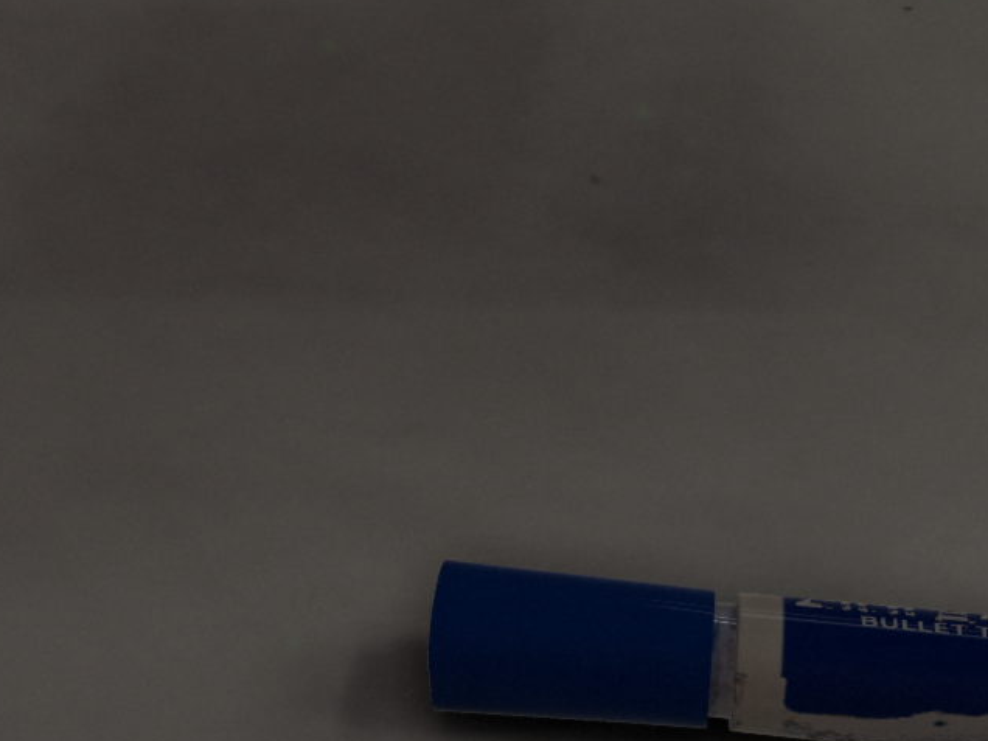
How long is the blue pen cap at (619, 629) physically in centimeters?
3.0 cm.
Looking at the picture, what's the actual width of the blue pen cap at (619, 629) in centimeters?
1.6 cm.
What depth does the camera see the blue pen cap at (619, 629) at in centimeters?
18.6 cm.
